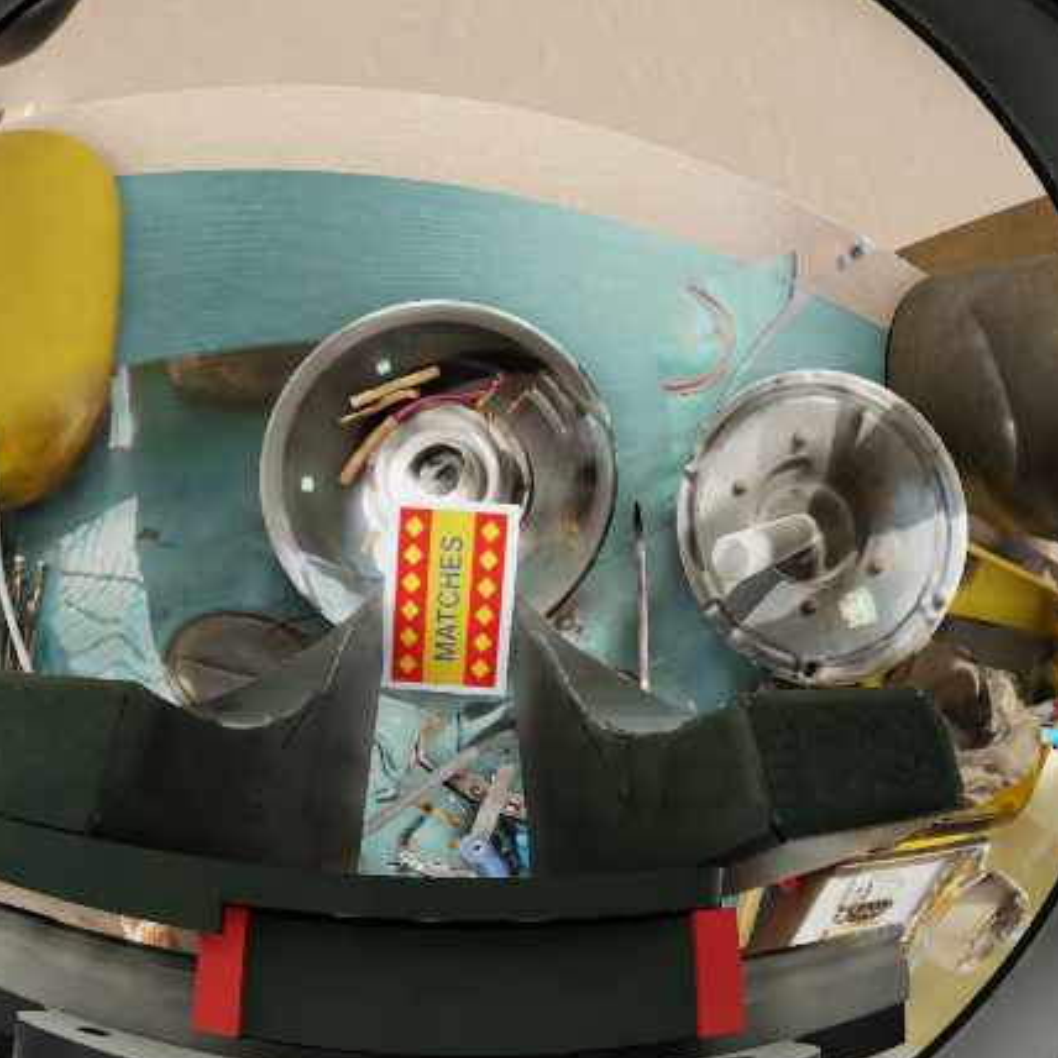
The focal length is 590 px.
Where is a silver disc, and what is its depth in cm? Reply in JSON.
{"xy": [819, 507], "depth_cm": 17.5}
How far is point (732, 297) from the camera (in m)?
0.220
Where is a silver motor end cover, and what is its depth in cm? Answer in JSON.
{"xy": [300, 453], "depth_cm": 22.6}
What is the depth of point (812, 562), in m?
0.182
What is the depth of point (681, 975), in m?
0.027
